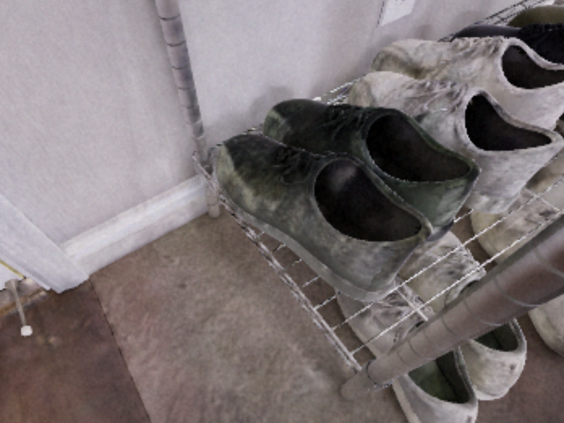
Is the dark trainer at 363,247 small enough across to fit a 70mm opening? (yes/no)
No

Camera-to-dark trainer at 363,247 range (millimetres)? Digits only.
305

